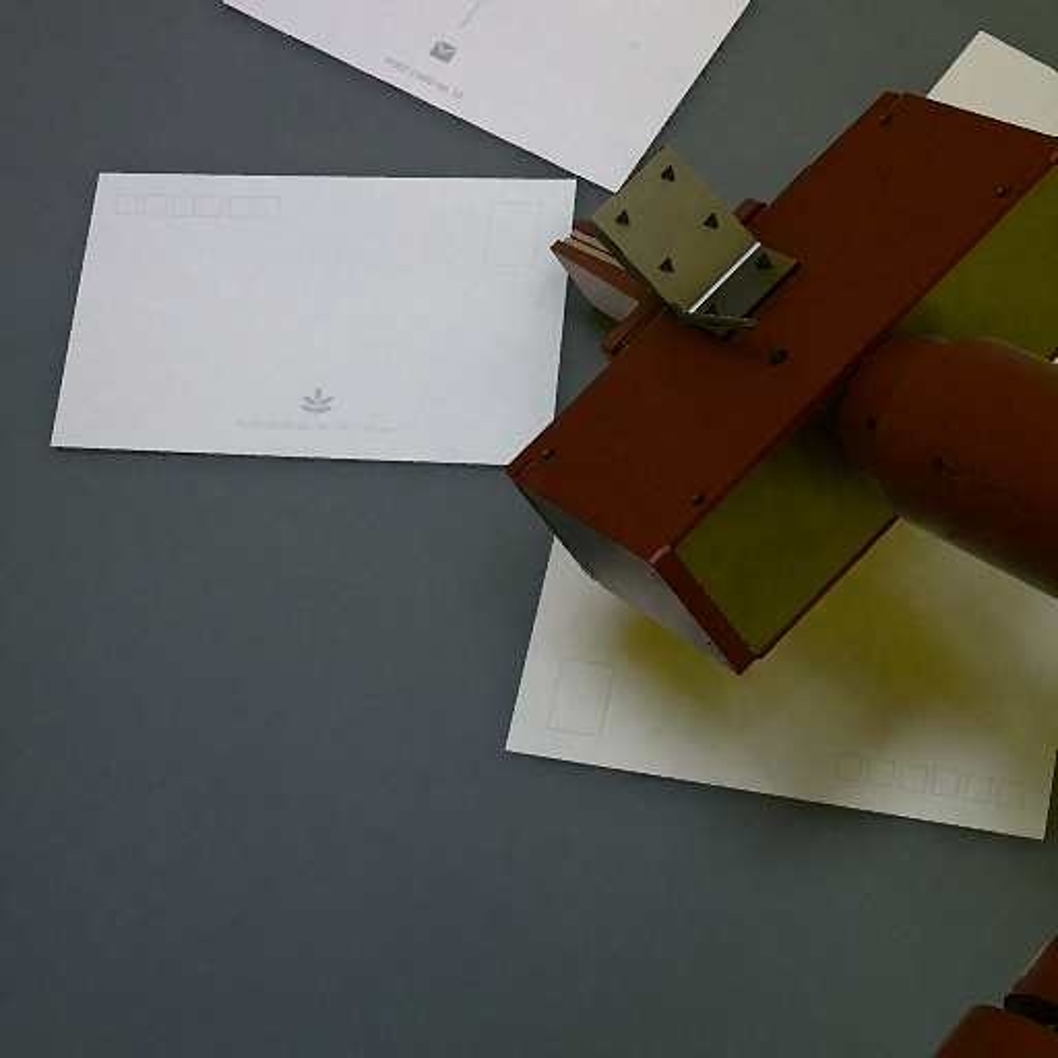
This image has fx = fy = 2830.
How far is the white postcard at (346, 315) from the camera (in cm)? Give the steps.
Real size ≈ 14.2 cm
Edge pixels: (76, 305), (561, 323)
Size in pixels = √((561 - 76)² + (323 - 305)²) = 485 px
Distance from the camera = focal length · real size / size in pixels = 2830 · 14.2 / 485 = 82.9 cm
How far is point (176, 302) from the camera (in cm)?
81.8
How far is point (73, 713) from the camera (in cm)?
76.9
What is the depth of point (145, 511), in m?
0.793
